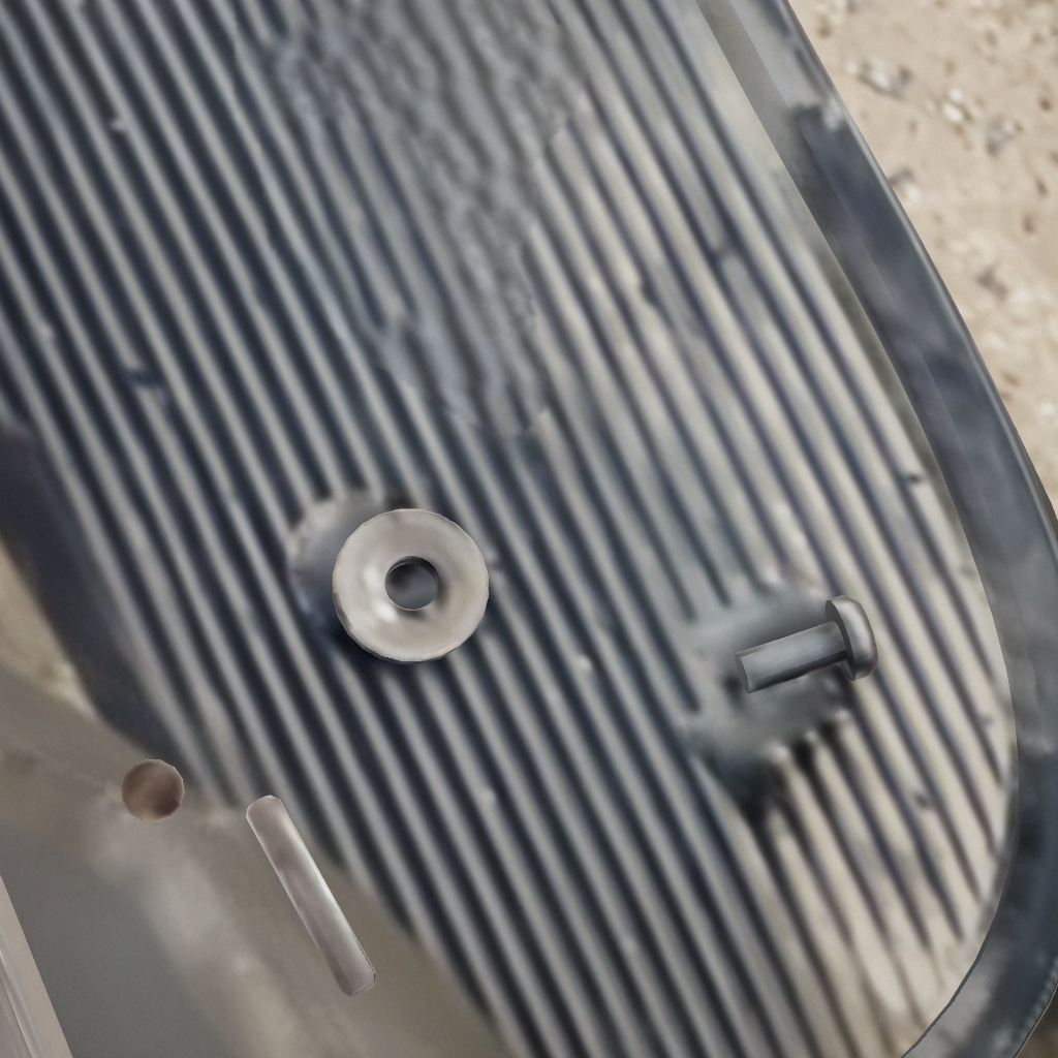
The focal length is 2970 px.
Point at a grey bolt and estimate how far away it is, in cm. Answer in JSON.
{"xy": [825, 641], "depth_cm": 40.8}
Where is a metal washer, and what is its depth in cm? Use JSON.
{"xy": [470, 590], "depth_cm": 40.9}
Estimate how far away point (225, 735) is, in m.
0.41
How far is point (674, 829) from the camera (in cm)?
40.7
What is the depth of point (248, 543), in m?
0.41
